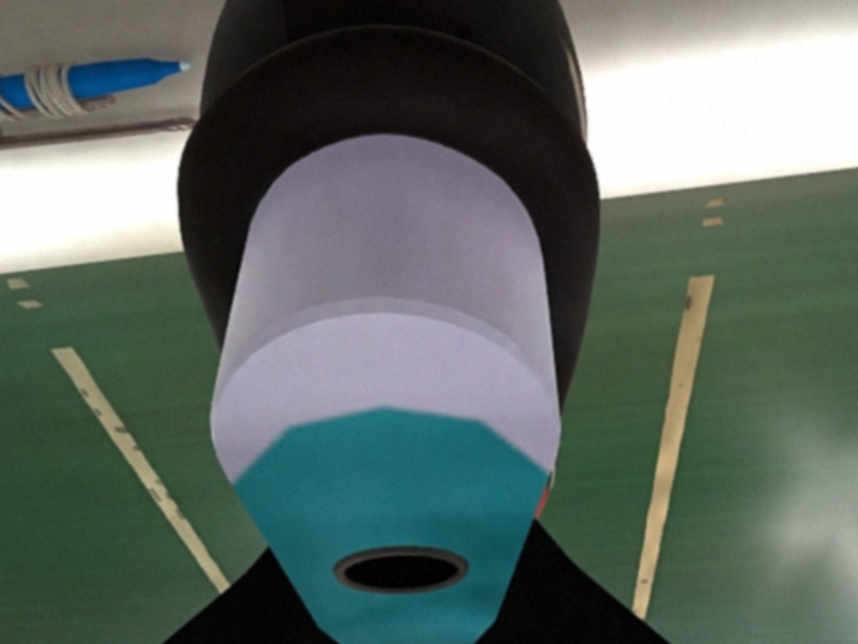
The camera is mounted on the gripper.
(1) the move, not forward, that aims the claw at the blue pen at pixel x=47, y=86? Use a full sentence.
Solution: Depth aside, aligning with the blue pen at pixel x=47, y=86 needs a move of 4.3 inches to the left and 2.9 inches up.
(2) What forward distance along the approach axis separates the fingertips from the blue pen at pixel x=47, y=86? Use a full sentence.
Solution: For the fingertips to be even with the blue pen at pixel x=47, y=86, the arm must advance 3.8 inches.
